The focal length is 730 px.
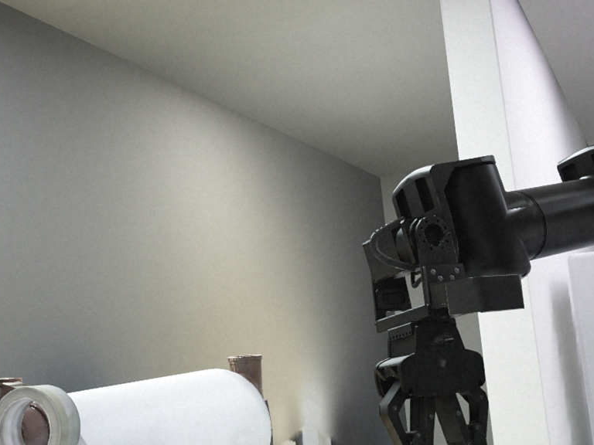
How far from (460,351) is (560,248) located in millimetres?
185

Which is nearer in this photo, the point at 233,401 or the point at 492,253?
the point at 233,401

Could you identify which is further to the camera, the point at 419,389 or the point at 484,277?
the point at 419,389

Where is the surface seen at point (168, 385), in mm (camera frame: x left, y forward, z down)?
(91, 522, 116)

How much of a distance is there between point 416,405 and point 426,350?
55mm

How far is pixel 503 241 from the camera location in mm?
704

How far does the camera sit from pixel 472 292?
1.864 ft

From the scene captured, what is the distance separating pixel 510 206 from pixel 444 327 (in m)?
0.149

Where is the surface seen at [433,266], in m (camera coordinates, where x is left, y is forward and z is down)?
(-0.119, 0.641, 0.039)

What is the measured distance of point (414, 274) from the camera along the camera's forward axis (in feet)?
2.271

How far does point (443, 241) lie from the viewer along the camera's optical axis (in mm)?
659

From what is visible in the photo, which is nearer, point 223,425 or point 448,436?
point 223,425

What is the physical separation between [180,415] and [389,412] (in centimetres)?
22.0

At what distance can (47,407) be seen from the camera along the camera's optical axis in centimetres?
34.4

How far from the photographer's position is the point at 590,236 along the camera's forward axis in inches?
30.58

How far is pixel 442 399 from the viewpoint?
0.665 m

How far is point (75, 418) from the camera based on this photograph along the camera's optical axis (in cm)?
35.2

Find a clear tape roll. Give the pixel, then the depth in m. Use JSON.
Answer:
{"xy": [52, 396], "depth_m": 0.348}
